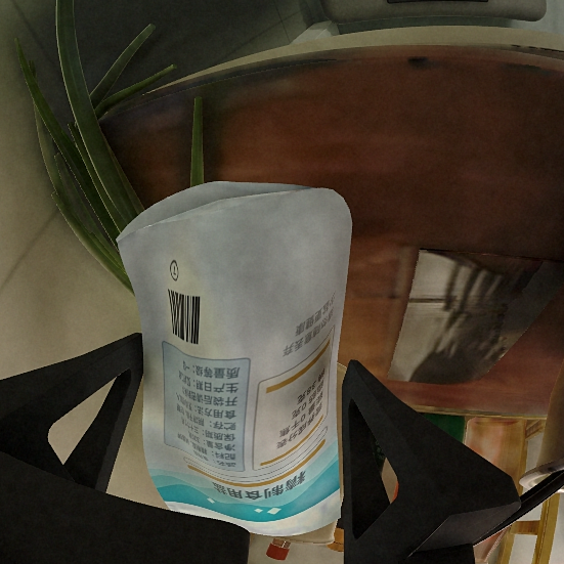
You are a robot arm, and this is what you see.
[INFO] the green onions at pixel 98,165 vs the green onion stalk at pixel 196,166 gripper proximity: The green onion stalk
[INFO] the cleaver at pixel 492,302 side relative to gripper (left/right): Right
